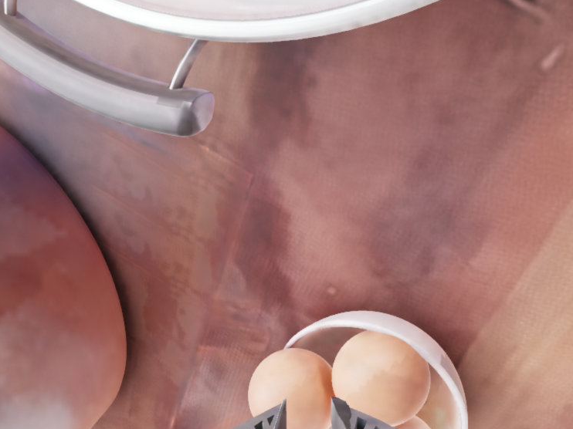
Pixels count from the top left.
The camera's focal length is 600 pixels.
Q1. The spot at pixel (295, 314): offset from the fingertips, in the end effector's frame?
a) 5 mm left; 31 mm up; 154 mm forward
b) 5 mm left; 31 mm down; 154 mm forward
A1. b

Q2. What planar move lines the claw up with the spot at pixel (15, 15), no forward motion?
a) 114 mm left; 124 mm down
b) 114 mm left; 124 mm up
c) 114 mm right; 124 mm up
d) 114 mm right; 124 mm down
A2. b

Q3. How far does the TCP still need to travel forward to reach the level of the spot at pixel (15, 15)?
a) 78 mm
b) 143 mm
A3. a

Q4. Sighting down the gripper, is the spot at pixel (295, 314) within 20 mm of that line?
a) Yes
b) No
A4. b

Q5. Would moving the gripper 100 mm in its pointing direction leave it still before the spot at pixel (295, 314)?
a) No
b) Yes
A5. b

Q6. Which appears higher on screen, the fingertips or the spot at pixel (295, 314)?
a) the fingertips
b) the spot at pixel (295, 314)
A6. b

